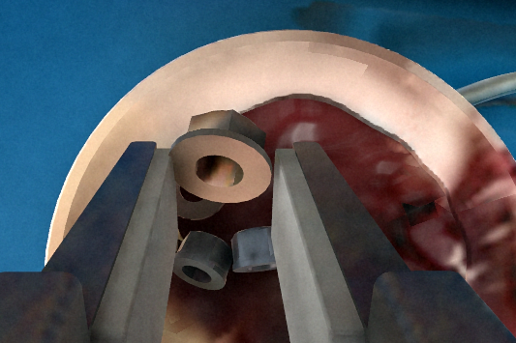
Relative to the gripper, how far over to the left or right is the dark grey nut at pixel <211, 268>? In millimeters, please.
Answer: Left 3 millimetres.
Teleop check: in the wrist view, should I jog up or down to line up with the dark grey nut at pixel <211, 268>, and how far? In millimeters, please.
Answer: Down 30 millimetres.
